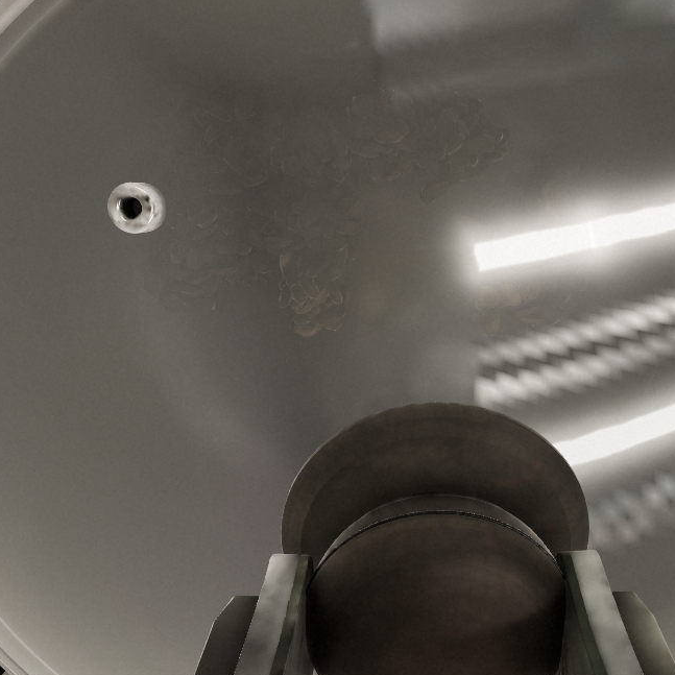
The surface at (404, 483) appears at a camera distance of 11 centimetres.
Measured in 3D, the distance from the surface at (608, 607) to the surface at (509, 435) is 3 centimetres.
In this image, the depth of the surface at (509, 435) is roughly 11 centimetres.
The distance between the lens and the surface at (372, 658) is 10 centimetres.
